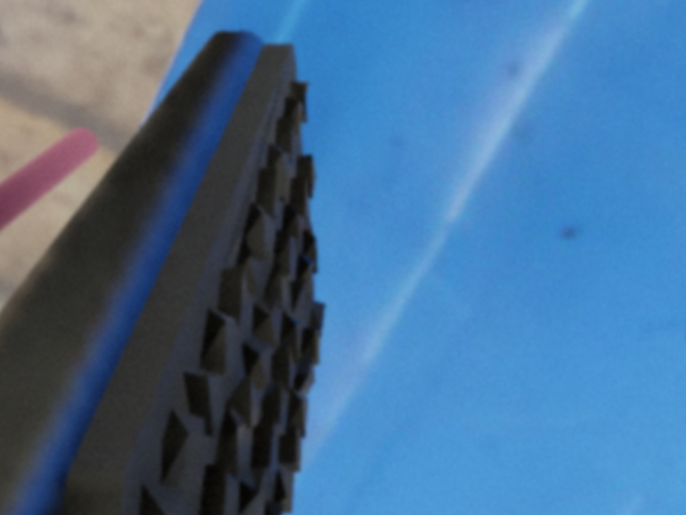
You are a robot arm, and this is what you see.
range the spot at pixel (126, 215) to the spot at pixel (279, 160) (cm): 1.5
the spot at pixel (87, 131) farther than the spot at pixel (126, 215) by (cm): 67.4
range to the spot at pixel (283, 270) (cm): 7.7
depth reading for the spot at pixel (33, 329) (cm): 5.2
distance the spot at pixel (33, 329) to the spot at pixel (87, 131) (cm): 70.1
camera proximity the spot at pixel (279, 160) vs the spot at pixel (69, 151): spot at pixel (279, 160)
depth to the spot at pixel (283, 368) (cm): 7.7
